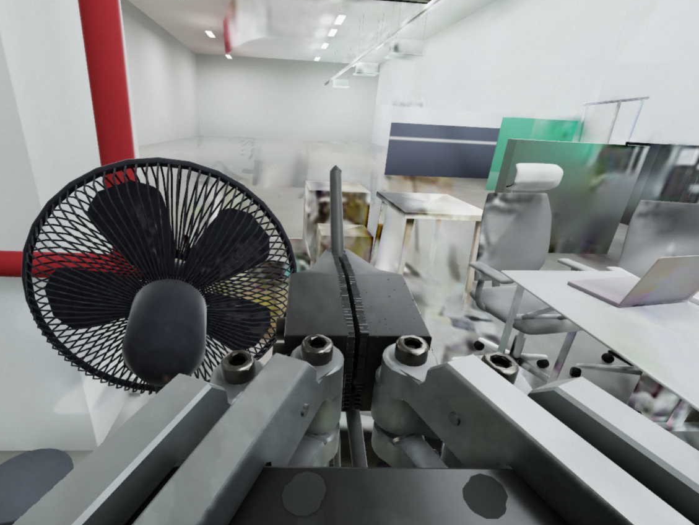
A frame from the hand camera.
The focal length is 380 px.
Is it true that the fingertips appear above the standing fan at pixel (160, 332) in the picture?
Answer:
Yes.
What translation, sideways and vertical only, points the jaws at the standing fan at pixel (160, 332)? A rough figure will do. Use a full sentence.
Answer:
Relative to where the gripper currently aims, the standing fan lies 21 cm to the left and 25 cm down.
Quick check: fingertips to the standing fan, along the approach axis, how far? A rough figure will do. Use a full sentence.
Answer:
Along the tool axis, the standing fan sits beyond the tool tip by 30 cm.
